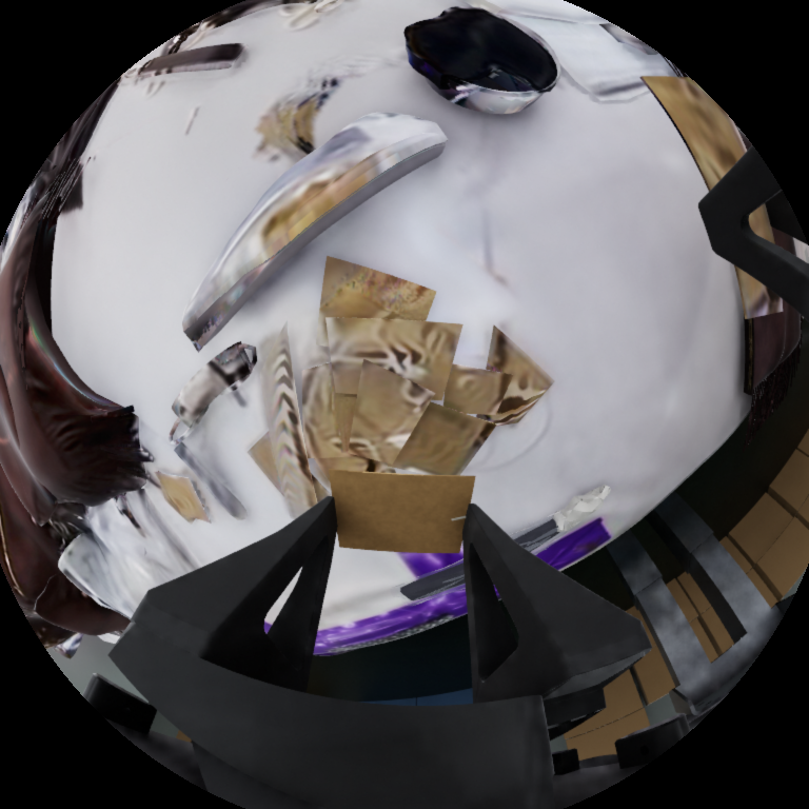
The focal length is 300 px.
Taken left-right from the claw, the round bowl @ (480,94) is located 4 cm right.
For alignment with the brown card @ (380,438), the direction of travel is left.
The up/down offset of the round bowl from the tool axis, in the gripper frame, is 19 cm up.
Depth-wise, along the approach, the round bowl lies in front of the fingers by 7 cm.
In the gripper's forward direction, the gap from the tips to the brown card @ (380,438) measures 8 cm.
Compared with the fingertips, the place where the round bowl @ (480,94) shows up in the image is higher.
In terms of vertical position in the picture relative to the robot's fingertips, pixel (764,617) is further down.
